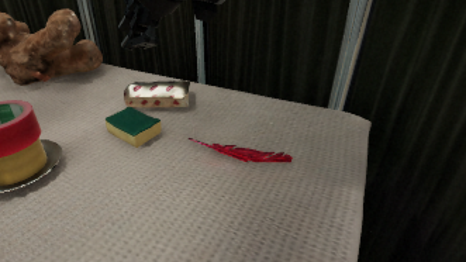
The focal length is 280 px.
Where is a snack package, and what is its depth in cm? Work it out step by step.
Position in the image: (152, 90)
Endpoints: (123, 93), (188, 93)
Apparent size = 188 − 123 = 65 px
True size ≈ 14.6 cm
Distance = focal length × true size ÷ apparent size = 280 × 14.6 ÷ 65 = 62.9 cm
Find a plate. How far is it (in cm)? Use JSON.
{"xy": [55, 151], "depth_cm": 50.1}
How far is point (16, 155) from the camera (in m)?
0.423
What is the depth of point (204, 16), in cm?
43.9
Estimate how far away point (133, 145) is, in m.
0.519
